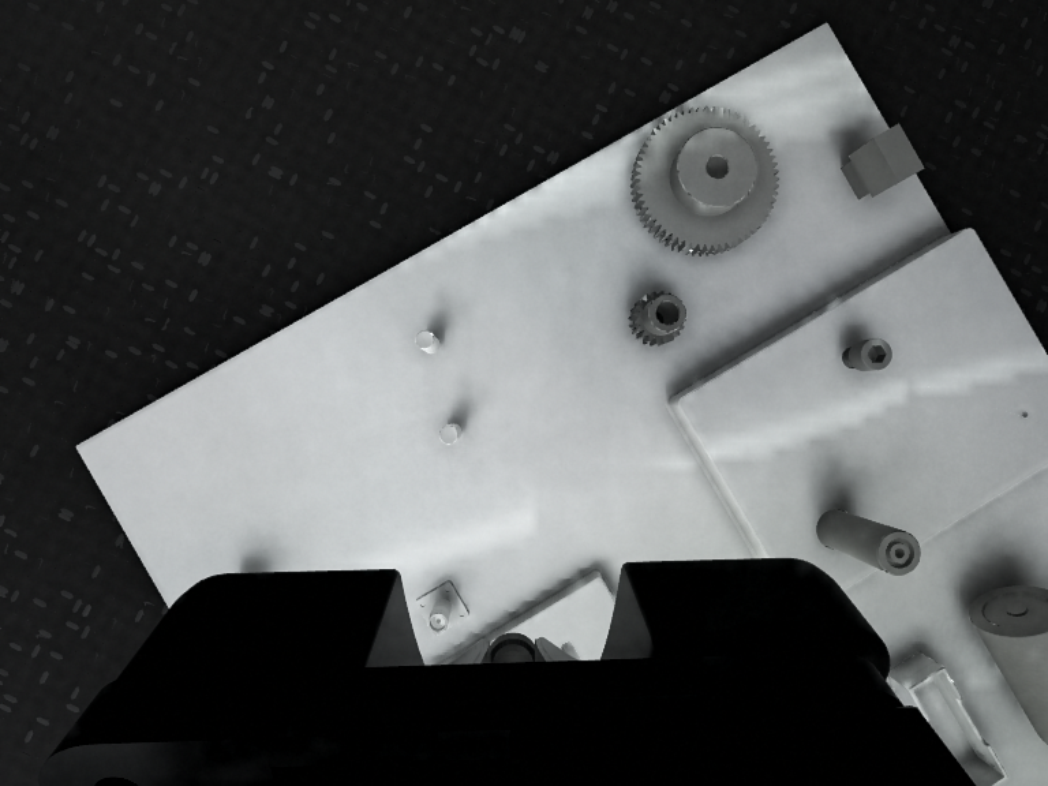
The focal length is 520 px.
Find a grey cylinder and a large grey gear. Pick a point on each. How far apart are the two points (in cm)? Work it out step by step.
Grey cylinder: at (883, 539), depth ≈ 18.3 cm
Large grey gear: at (712, 154), depth ≈ 21.4 cm
Offset across the image ≈ 15.7 cm
Depth offset = 21.4 - 18.3 = 3.1 cm
Straight-line distance = sqrt(offset across the image^2 + depth offset^2) = sqrt(15.7^2 + 3.1^2) = 16.0 cm
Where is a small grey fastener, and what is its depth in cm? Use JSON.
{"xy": [876, 348], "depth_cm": 20.9}
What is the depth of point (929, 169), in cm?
24.5
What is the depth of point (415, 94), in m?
0.238
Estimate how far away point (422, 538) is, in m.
0.227
